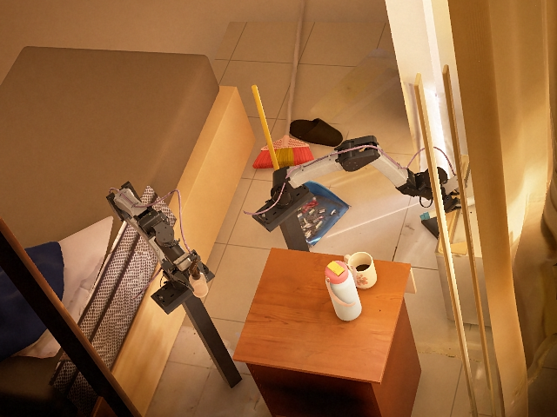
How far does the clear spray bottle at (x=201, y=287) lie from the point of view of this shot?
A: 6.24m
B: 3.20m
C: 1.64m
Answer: B
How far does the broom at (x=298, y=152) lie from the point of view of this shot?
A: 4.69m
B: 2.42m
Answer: A
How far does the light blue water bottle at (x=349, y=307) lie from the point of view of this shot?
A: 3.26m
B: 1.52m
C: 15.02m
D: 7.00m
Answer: A
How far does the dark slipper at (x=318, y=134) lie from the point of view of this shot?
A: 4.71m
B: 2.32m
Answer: A
